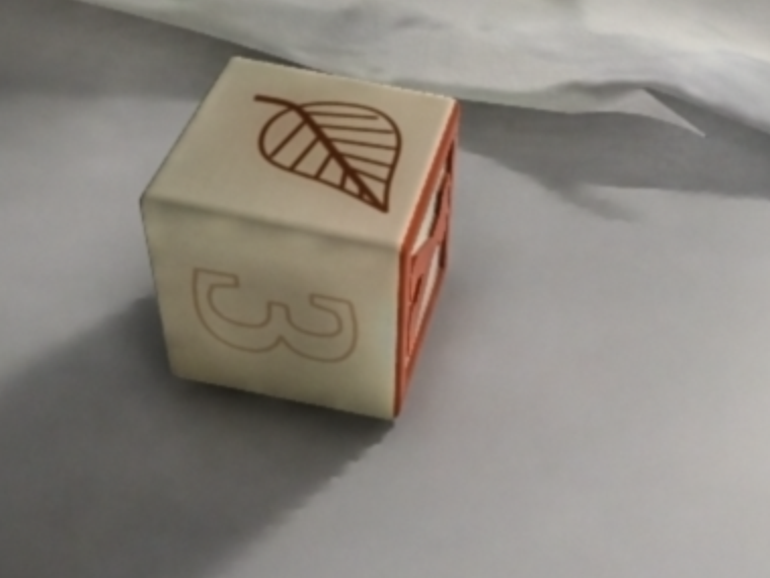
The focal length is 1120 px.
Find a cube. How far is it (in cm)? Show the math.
Pixel: (298, 297)
Edge pixels: (261, 393), (325, 73)
Apparent span = sqrt((325 - 261)^2 + (393 - 73)^2) = 326 px
True span ≈ 4.1 cm
Distance from the camera = focal length * true span / apparent span = 1120 * 4.1 / 326 = 14.1 cm
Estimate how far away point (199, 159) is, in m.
0.13
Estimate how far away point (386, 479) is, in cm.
13.9
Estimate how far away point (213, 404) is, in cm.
14.4
